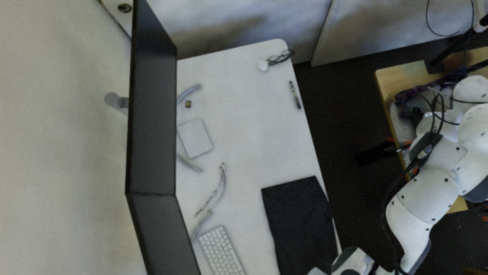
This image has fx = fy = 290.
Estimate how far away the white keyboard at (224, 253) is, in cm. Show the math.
Real size ≈ 11.5 cm
Edges: (209, 261), (234, 249)
Size in the image = √((234 - 209)² + (261 - 249)²) = 28 px
Depth = focal length · real size / size in the image = 290 · 11.5 / 28 = 119.1 cm
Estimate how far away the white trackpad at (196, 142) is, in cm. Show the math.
Real size ≈ 15.8 cm
Edges: (188, 123), (201, 154)
Size in the image = √((201 - 188)² + (154 - 123)²) = 34 px
Depth = focal length · real size / size in the image = 290 · 15.8 / 34 = 134.8 cm
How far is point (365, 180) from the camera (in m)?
2.003
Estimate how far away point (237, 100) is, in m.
1.373
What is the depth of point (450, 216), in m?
1.923
